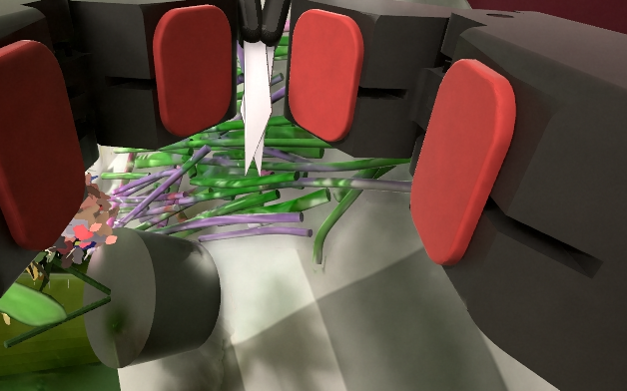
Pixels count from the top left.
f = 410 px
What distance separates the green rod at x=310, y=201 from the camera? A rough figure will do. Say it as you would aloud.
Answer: Twenty-five centimetres
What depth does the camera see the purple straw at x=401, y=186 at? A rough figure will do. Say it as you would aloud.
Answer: Twenty-one centimetres
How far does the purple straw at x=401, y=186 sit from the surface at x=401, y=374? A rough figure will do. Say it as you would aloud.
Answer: Ten centimetres
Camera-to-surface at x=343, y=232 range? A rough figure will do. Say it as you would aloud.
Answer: Twenty-five centimetres
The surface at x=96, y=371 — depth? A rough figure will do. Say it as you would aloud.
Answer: Forty-three centimetres
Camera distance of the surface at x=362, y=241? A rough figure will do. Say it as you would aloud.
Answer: Twenty-four centimetres
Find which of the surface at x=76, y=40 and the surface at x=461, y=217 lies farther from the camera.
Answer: The surface at x=76, y=40
